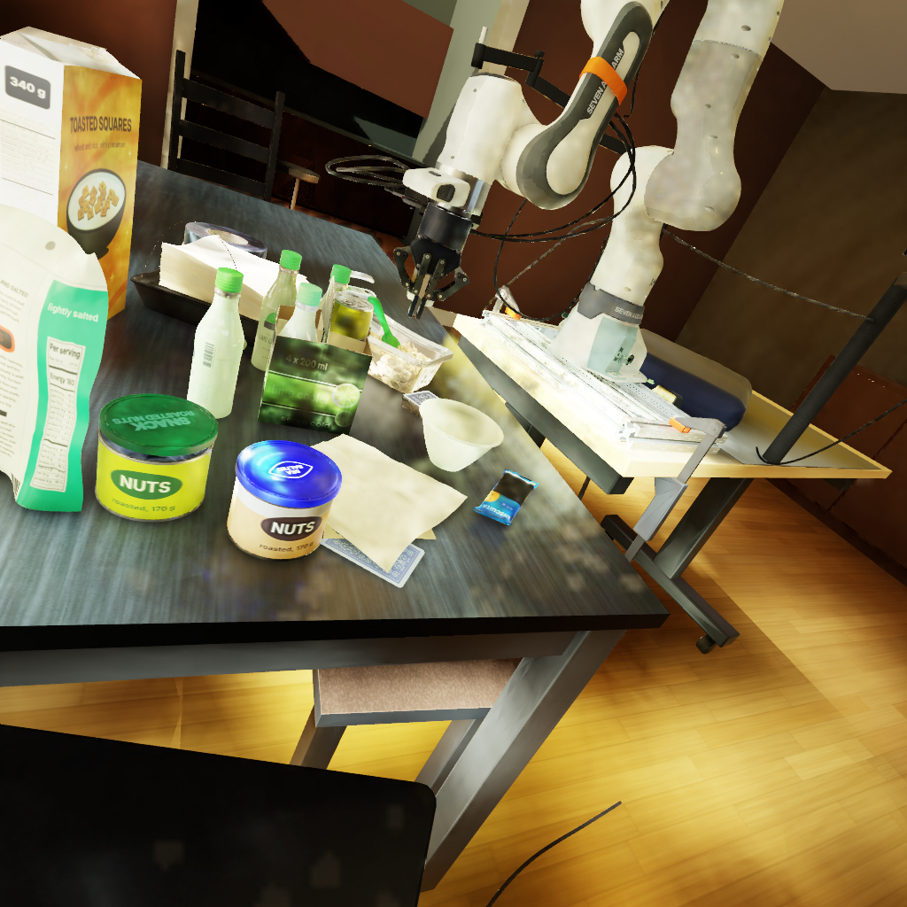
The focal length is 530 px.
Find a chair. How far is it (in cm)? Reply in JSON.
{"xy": [183, 89], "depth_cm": 195.7}
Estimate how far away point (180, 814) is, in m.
0.521
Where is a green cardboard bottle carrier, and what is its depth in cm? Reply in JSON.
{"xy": [329, 368], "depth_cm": 62.3}
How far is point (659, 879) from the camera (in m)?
1.102
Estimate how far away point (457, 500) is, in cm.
63.1
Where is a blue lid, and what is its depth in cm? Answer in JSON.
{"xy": [268, 478], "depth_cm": 44.0}
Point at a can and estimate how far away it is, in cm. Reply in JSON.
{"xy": [118, 490], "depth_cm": 42.7}
